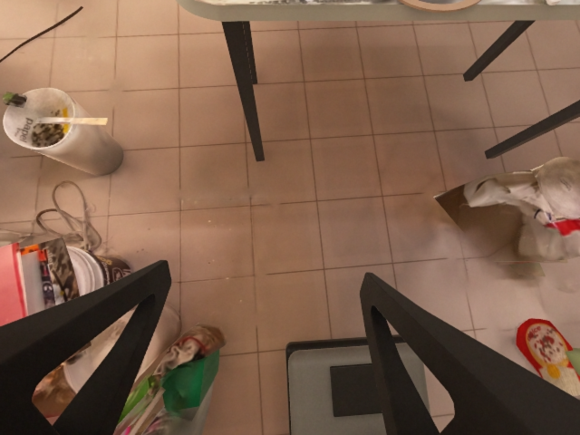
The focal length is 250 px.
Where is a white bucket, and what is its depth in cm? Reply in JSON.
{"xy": [91, 146], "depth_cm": 93.2}
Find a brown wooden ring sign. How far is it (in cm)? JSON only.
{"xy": [430, 6], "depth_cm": 31.8}
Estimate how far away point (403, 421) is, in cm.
8.3
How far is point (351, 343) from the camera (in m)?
0.93
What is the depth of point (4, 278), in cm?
63.0
